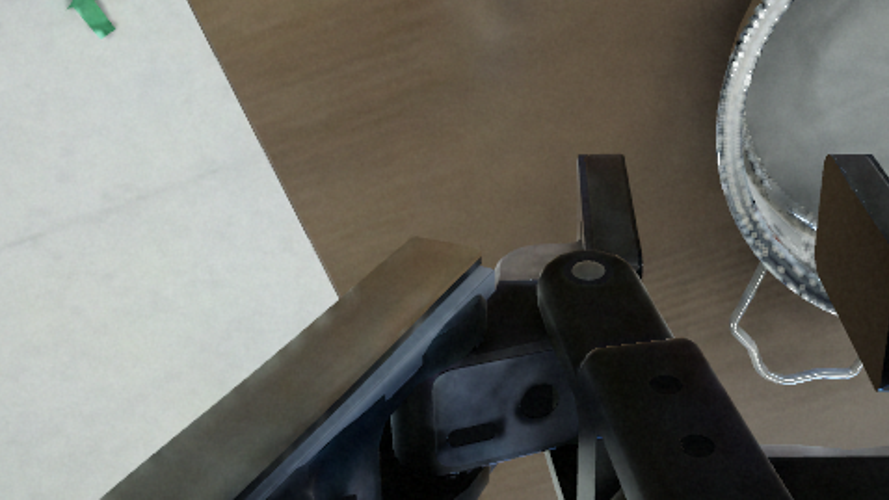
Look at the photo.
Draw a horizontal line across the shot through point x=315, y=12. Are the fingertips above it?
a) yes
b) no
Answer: b
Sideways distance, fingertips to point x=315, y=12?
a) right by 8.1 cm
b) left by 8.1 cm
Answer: b
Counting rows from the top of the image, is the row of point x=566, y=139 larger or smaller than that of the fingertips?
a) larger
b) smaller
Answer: b
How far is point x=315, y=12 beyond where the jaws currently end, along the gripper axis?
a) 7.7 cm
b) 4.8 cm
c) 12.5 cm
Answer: a
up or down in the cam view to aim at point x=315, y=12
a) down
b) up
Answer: b
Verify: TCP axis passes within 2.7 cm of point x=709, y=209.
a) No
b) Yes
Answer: a
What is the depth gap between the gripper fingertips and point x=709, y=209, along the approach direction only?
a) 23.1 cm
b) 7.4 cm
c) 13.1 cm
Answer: b
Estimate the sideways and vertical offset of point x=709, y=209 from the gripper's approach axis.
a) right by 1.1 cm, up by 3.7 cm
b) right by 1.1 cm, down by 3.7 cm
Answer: b
